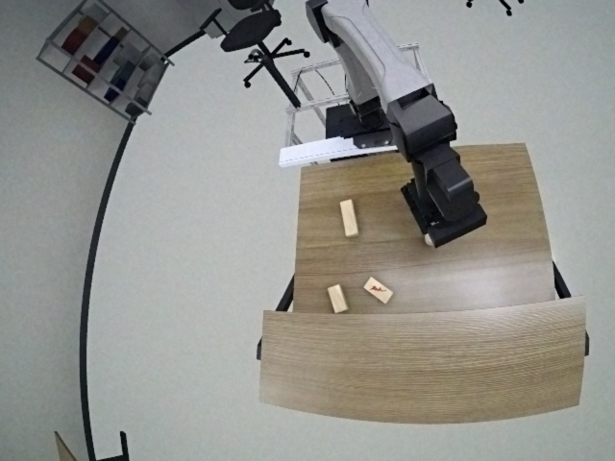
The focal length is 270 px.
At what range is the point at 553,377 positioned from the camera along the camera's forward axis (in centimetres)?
28.1

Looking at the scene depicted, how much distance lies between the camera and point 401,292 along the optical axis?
0.567m

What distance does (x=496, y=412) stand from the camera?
1.012ft

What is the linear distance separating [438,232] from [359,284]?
285 millimetres

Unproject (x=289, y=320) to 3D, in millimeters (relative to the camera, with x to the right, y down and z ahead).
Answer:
(-35, 175, 512)

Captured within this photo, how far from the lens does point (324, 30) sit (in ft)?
1.149

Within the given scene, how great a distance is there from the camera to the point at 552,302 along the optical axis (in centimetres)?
32.2

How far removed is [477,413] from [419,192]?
39.2 centimetres

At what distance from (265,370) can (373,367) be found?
0.713 ft

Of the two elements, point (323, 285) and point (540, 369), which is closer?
point (540, 369)

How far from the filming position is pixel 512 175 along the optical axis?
52.2 cm

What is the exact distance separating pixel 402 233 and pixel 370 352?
0.287m

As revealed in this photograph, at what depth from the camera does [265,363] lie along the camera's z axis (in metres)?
0.504

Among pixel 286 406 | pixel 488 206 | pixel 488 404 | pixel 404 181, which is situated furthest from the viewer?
pixel 404 181

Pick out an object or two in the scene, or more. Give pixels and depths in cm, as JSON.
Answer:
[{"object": "long light wooden block", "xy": [349, 210], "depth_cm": 65.7}, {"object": "plain wooden block", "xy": [338, 299], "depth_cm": 60.6}]

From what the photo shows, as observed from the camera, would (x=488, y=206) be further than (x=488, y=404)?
Yes

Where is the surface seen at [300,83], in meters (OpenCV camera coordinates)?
(-0.029, -0.599, 1.001)

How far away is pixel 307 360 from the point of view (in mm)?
473
